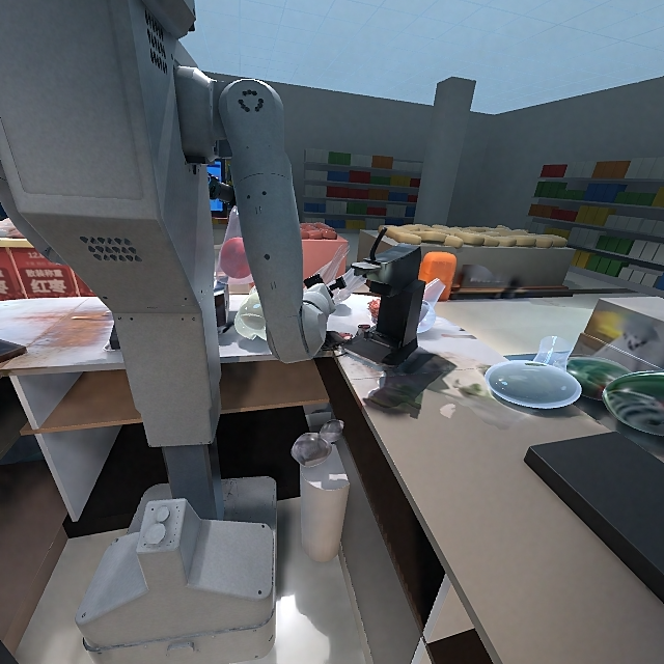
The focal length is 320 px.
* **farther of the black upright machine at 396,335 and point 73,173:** black upright machine at 396,335
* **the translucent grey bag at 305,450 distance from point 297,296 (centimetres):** 69.3
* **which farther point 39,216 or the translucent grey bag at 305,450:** translucent grey bag at 305,450
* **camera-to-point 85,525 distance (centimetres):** 127.0
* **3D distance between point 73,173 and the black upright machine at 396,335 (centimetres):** 97.2
